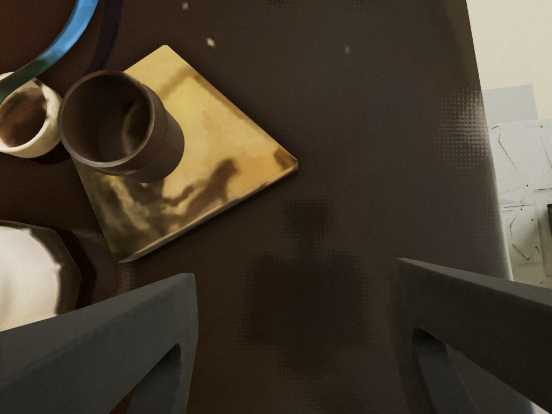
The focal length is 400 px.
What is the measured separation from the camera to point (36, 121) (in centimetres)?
18.0

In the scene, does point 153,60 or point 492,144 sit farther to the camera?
point 492,144

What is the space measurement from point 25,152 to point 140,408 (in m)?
0.15

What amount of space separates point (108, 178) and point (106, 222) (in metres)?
0.02

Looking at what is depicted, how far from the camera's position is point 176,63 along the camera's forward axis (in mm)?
165

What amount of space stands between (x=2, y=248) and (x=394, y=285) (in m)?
0.14

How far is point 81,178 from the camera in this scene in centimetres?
16.2

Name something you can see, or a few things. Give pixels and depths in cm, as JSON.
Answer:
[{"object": "dark open cylinder", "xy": [114, 103], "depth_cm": 14.6}]

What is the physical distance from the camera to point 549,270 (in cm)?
84.9

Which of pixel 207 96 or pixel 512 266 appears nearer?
pixel 207 96

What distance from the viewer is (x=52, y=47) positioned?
0.552 ft

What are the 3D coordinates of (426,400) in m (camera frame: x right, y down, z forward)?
(0.023, 0.030, 0.062)

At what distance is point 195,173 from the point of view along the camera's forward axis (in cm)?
15.9

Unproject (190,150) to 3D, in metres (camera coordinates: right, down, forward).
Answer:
(-0.035, -0.023, 0.161)

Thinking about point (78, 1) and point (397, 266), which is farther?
point (78, 1)

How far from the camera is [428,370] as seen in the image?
64 millimetres

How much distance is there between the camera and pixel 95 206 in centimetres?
16.1
